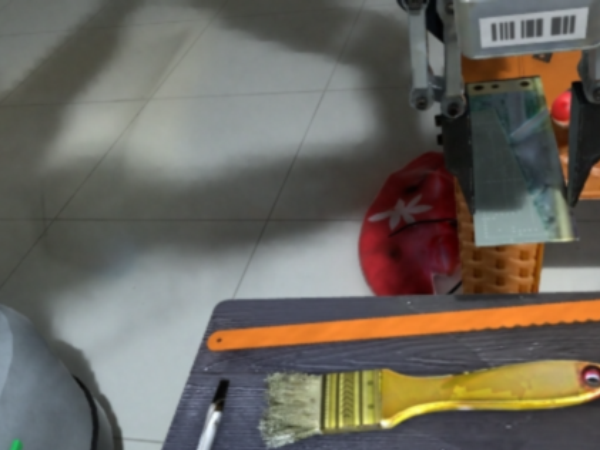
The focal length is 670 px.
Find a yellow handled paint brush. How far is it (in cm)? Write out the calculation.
Position in the image: (490, 389)
Opposite edges: (263, 411), (599, 364)
Apparent span = sqrt((599 - 263)^2 + (411 - 364)^2) = 339 px
Actual span: about 17.9 cm
Distance from the camera = focal length * actual span / apparent span = 670 * 17.9 / 339 = 35.4 cm
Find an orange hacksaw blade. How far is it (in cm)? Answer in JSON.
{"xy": [449, 325], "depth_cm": 39.4}
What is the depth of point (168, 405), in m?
0.867
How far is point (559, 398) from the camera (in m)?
0.338
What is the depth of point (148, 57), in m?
1.702
